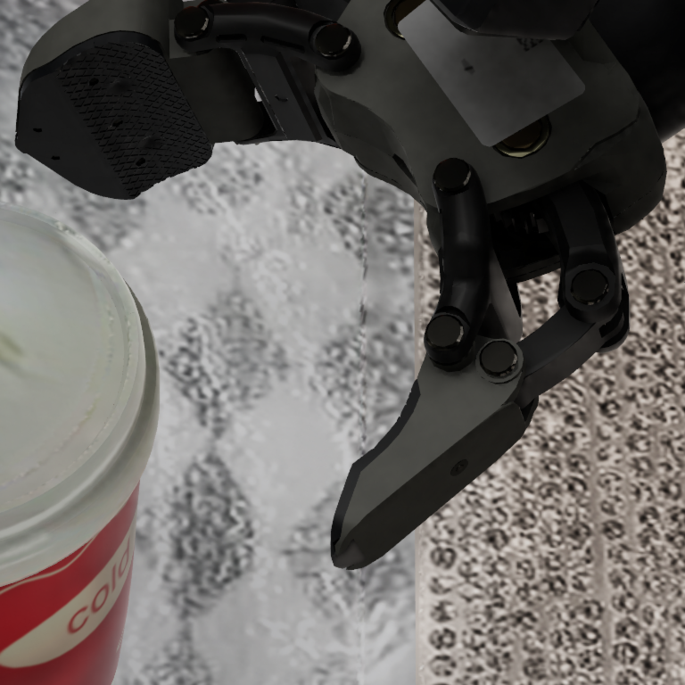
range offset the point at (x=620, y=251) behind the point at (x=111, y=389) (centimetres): 16
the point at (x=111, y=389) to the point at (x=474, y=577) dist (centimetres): 13
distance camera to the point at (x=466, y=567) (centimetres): 64
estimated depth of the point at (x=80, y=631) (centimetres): 57
